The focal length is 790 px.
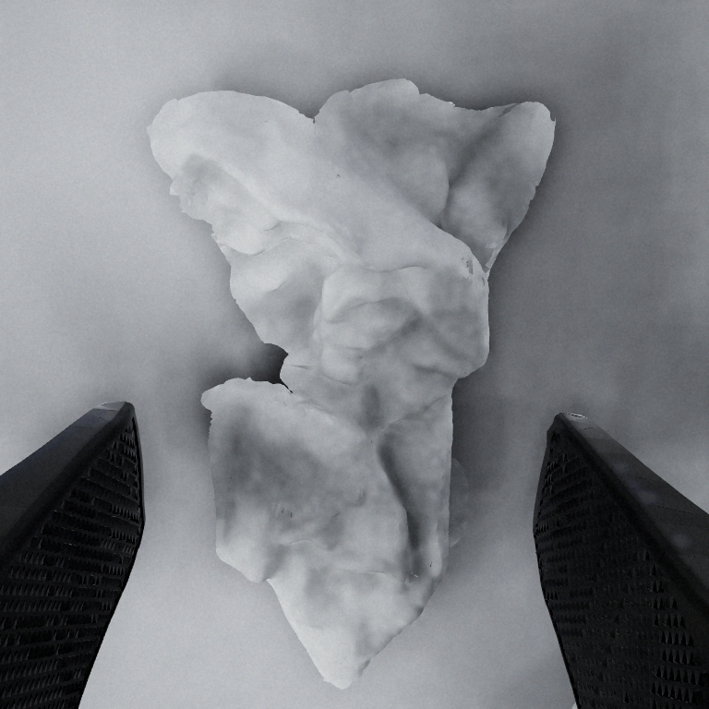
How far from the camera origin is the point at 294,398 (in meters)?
0.12

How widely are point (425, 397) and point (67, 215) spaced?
6.1 centimetres

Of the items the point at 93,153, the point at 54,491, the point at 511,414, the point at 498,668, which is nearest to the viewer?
the point at 54,491

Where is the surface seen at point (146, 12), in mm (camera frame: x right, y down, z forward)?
(-28, -46, 108)

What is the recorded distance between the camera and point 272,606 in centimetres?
15.8

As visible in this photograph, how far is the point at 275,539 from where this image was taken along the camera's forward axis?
12.4 centimetres

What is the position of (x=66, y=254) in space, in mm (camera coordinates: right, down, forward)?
(-45, -16, 124)

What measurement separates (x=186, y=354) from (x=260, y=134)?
0.177 feet

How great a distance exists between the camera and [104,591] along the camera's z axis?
4.38 inches

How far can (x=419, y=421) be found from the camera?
11.8 centimetres

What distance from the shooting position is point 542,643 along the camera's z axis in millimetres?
162

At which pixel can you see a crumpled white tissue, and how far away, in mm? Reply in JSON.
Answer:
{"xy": [371, 523], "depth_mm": 118}

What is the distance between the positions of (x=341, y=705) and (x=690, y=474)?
0.289ft

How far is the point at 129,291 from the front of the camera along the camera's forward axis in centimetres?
12.6

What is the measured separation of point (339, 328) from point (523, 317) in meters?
0.03

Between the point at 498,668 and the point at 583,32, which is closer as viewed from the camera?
the point at 583,32

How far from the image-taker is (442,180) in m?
0.10

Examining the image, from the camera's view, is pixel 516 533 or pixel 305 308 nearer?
pixel 305 308
